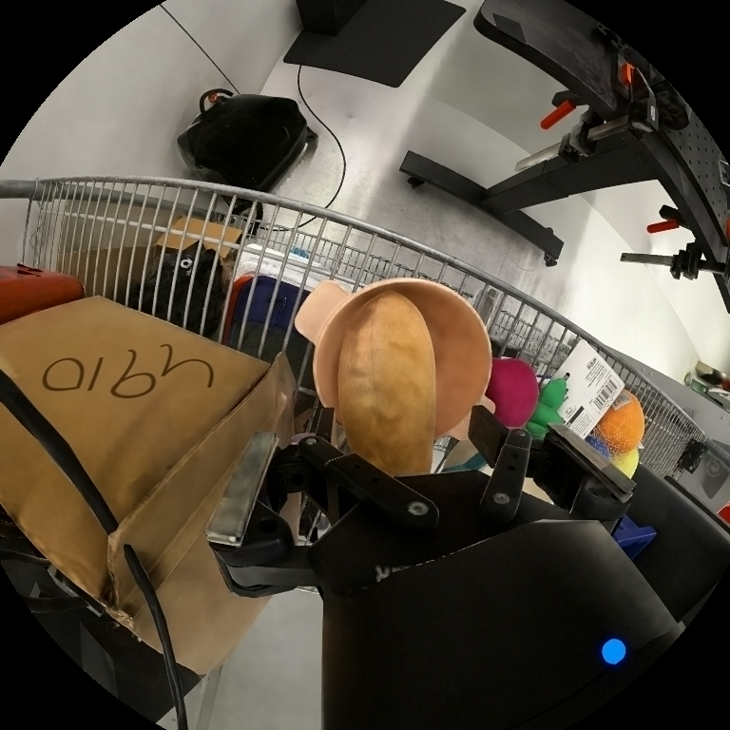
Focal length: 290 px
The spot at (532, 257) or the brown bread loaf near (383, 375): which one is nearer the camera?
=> The brown bread loaf near (383, 375)
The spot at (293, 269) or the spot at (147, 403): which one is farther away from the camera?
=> The spot at (293, 269)
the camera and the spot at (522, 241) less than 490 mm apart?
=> No
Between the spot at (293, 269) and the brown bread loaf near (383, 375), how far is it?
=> 510 mm
